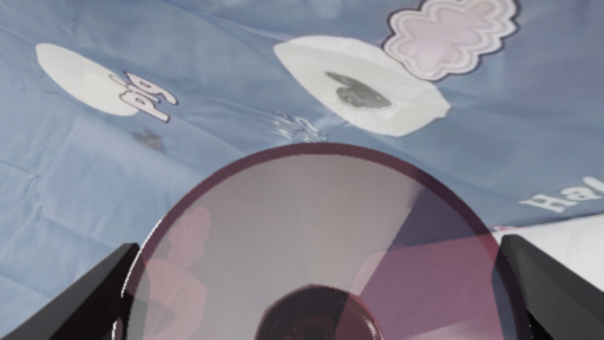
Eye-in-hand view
Is the separation between the spot at pixel (578, 308) and the camera under 5 cm?
no
Find the depth of the spot at pixel (537, 278).
roughly 8.9 cm
What's the straight distance from the spot at pixel (527, 254) over to the spot at pixel (537, 278)?
roughly 0.6 cm
Tell me the distance from the viewpoint to the spot at pixel (100, 272).
roughly 9.2 cm
